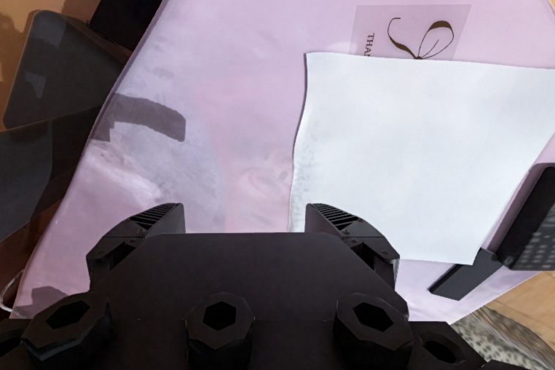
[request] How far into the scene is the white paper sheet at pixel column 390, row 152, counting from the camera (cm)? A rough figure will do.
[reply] Approximately 33 cm.
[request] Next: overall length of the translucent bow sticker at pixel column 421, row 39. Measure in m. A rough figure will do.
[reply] Approximately 0.13 m.
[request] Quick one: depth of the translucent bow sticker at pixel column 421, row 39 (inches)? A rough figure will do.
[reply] Approximately 11 in.
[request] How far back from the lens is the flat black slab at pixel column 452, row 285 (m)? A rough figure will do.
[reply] Approximately 0.45 m.
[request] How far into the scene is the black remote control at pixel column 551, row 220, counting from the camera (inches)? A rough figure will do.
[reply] Approximately 14 in.
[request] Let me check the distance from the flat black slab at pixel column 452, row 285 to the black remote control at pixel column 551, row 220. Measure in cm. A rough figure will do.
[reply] Approximately 19 cm.
